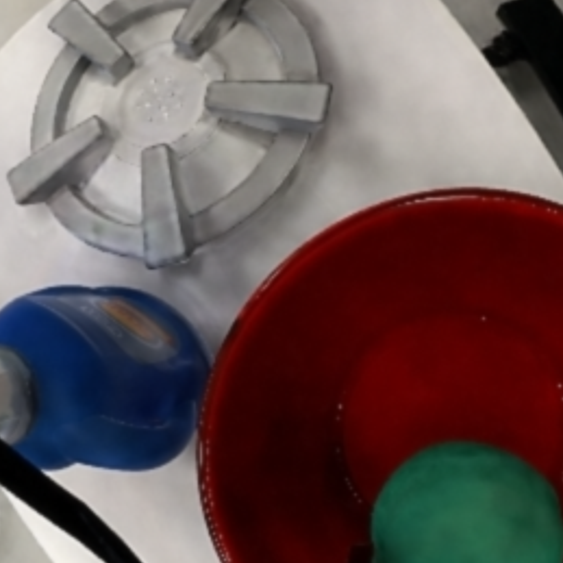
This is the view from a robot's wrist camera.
the green ball near [457, 509] depth - 0.13 metres
depth at the blue bottle near [96, 348] - 0.15 metres
point [135, 109] depth from viewpoint - 0.22 metres
point [355, 20] ↔ point [135, 109] distance - 0.10 metres
